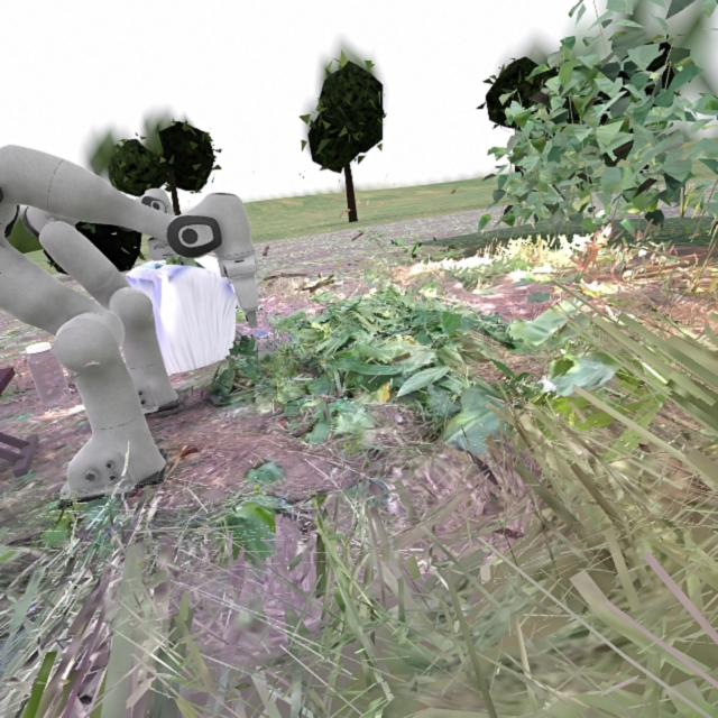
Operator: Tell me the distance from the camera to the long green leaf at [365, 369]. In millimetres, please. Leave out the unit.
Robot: 1390
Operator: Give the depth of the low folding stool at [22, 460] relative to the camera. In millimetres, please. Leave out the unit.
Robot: 1271
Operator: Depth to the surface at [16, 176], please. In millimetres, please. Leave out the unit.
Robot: 879
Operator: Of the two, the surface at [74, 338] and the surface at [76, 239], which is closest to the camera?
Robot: surface at [74, 338]
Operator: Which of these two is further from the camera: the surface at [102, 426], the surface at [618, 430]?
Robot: surface at [102, 426]
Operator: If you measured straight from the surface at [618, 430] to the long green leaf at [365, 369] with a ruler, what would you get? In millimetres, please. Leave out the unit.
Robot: 713
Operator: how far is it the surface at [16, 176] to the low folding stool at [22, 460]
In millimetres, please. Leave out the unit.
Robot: 774
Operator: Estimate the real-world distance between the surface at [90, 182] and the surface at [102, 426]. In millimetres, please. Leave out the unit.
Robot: 507
